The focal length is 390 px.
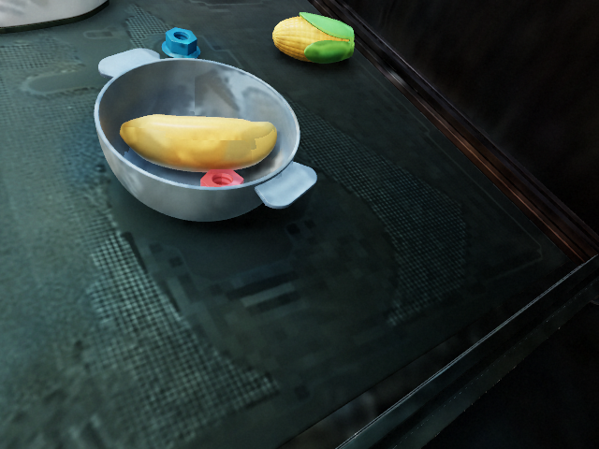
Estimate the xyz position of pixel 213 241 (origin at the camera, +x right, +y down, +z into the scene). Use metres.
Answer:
(-0.052, 0.011, 0.238)

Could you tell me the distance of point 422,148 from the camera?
352 mm

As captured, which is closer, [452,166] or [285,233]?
[285,233]

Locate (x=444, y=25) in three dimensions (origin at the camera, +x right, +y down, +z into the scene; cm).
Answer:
(13.7, -18.8, 36.8)

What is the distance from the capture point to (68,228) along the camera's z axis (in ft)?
0.72

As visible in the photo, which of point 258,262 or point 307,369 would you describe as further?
point 258,262

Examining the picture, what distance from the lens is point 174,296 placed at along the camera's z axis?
211mm

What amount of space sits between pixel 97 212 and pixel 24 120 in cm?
9.2

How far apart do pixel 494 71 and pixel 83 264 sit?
1.157 feet

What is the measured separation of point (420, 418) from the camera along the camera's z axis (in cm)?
19.2

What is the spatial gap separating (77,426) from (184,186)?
0.376 feet

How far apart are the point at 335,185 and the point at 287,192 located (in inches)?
3.64

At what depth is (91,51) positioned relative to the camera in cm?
31.7

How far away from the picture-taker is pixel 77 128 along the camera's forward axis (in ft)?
0.87

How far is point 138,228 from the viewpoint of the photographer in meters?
0.23

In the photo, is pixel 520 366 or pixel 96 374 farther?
pixel 520 366

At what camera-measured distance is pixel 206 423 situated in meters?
0.18
